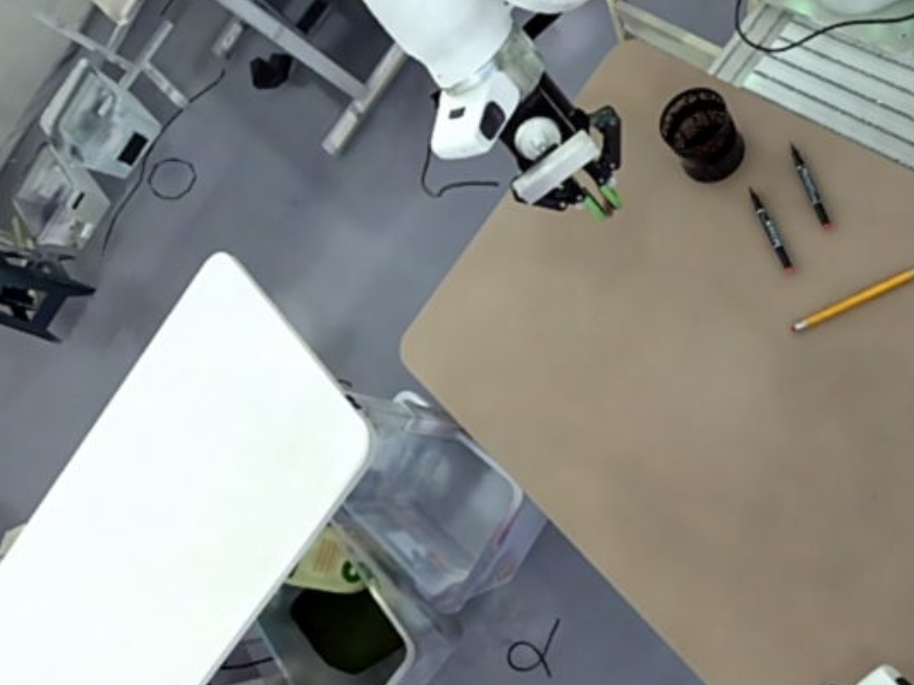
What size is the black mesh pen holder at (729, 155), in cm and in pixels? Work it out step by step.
Actual size ≈ 12.3 cm
Edge pixels: (680, 93), (723, 178)
Size in pixels = √((723 - 680)² + (178 - 93)²) = 95 px
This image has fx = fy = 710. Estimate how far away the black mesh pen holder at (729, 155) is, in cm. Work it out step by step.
Depth = focal length · actual size / size in pixels = 710 · 12.3 / 95 = 91.9 cm
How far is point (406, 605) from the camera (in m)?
1.818
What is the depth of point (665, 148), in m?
0.971
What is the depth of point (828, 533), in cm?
76.6
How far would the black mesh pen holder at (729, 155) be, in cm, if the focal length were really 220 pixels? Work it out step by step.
Depth = focal length · actual size / size in pixels = 220 · 12.3 / 95 = 28.5 cm
